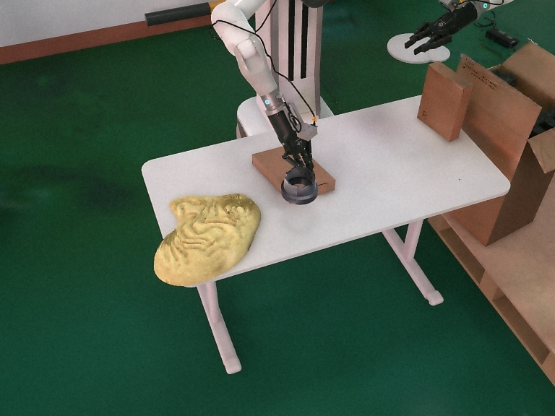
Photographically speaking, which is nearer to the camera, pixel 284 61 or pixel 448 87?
pixel 448 87

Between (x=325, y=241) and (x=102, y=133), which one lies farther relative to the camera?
(x=102, y=133)

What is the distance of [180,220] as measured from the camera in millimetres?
1958

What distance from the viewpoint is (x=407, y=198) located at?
81.27 inches

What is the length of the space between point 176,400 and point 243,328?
1.297 feet

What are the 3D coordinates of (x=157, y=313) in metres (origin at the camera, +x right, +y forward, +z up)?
(-0.507, 2.570, -0.448)

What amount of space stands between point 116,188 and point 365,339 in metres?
1.468

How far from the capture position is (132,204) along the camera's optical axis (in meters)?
3.009

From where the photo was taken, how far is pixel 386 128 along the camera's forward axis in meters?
2.324

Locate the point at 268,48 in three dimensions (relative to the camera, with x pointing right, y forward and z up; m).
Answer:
(-0.039, 2.635, 0.692)

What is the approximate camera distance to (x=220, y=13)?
1848mm

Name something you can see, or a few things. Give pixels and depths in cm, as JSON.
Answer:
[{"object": "small brown cardboard box", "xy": [436, 102], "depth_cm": 223.2}]

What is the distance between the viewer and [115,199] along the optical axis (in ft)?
9.953

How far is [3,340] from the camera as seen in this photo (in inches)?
97.73

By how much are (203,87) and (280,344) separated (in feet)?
5.992

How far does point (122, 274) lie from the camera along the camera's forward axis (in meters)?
2.715

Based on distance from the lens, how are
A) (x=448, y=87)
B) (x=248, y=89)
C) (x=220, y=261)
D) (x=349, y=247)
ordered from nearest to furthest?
(x=220, y=261), (x=448, y=87), (x=349, y=247), (x=248, y=89)

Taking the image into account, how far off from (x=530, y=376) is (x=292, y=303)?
3.237ft
